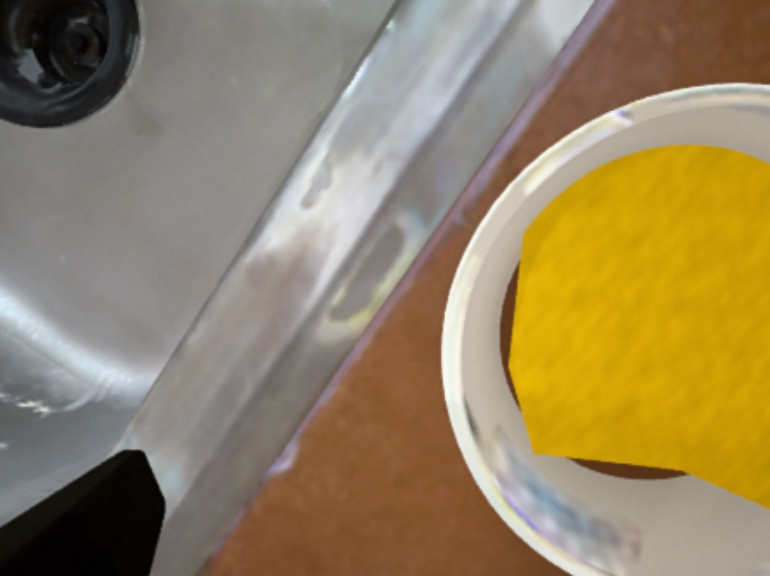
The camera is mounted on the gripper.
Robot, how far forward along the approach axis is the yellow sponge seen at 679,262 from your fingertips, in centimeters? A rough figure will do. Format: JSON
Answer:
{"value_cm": 6}
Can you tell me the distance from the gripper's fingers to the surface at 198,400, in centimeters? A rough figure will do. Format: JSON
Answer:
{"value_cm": 15}
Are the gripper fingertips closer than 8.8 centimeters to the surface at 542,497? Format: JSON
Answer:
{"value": true}
